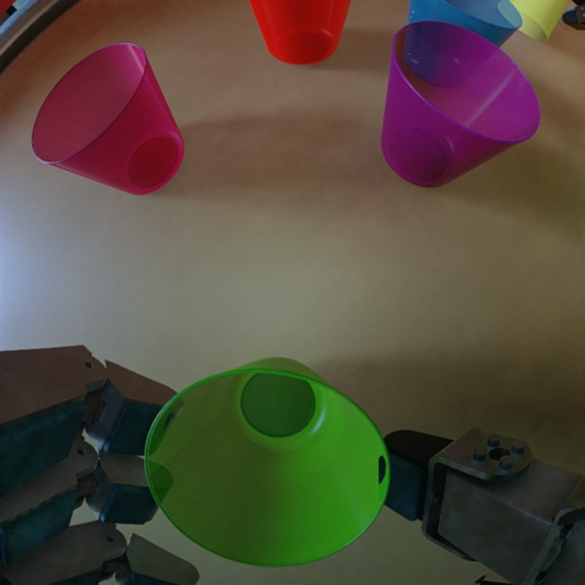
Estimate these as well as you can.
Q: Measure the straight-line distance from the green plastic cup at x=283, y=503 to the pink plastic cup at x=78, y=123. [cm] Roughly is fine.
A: 24 cm.
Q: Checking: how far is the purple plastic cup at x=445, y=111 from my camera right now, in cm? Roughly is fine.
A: 15 cm.
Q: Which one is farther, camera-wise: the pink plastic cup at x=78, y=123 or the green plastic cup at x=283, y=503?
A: The pink plastic cup.
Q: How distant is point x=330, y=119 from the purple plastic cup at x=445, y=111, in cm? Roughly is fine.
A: 8 cm.
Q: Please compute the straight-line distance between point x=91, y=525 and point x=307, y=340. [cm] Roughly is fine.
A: 15 cm.
